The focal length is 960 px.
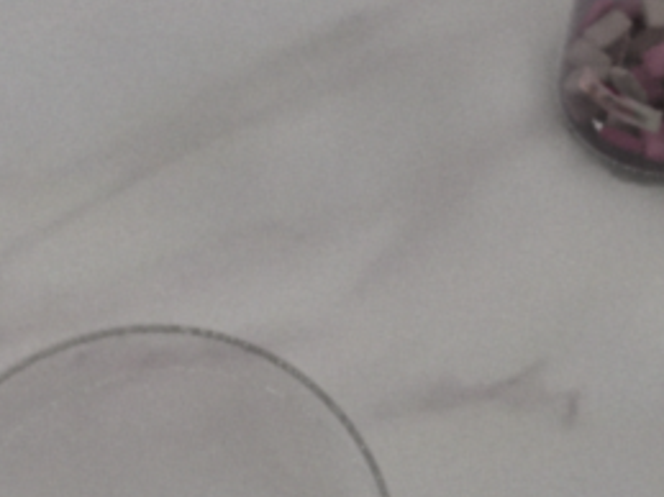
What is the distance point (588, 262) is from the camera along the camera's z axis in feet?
1.112

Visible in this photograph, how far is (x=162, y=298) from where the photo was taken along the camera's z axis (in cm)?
34.1

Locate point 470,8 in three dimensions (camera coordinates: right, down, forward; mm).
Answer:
(55, -95, 393)

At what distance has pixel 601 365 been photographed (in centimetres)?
32.1

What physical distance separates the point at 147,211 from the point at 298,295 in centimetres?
6.7

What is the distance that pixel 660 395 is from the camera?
31.5 cm

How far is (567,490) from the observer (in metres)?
0.302

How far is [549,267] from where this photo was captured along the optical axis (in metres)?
0.339

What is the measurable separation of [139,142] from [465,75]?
0.128 metres

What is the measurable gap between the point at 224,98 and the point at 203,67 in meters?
0.018

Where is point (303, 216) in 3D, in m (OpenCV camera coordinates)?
(-0.011, -0.011, 0.354)

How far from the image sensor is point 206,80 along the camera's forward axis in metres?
0.384

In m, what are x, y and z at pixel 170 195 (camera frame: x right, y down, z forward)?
(-0.061, -0.019, 0.361)

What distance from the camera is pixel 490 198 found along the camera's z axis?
35.3 centimetres

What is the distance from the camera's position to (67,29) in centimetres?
40.0
